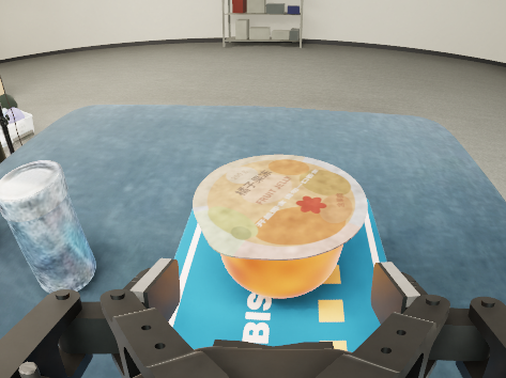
Only counting the approach direction, the cylindrical container at (42, 237) is forward of the fingertip plane by 2 inches.
The photo places the spot at (455, 249) at a depth of 11 inches.
Relative to the gripper, the cylindrical container at (42, 237) is on the left.
Centering the tool tip on the spot at (455, 249) calls for a sideways translation of 7 inches right.
